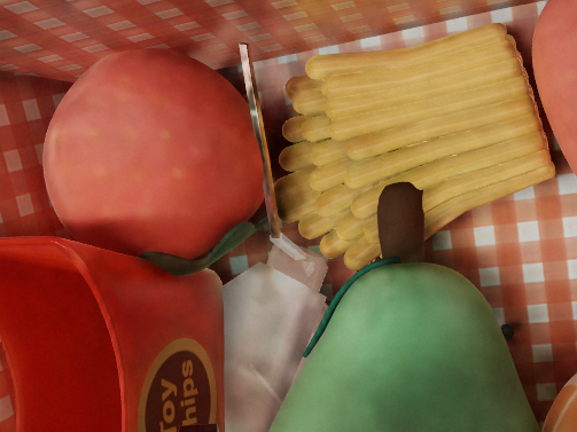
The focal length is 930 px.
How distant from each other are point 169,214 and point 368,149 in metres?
0.05

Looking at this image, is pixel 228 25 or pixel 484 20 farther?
pixel 484 20

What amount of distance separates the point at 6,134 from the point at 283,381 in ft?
0.29

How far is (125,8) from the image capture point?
181 mm

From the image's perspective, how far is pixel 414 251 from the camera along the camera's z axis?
0.710 ft

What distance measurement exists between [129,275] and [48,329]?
0.03m

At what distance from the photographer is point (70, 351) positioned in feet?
0.71

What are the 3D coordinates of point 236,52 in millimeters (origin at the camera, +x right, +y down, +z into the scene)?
(-13, -40, 227)

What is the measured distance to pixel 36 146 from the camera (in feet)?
0.72

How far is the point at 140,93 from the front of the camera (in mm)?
199

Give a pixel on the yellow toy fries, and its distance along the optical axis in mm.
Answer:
(438, 112), 214 mm

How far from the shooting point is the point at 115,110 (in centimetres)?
19.7

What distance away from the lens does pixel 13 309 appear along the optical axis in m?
0.20

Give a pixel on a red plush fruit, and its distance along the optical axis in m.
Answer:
(163, 157), 0.197 m

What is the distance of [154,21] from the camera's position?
0.19 meters

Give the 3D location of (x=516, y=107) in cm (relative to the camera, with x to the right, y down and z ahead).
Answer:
(5.1, -2.4, 21.1)

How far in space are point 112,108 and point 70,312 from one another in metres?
0.05
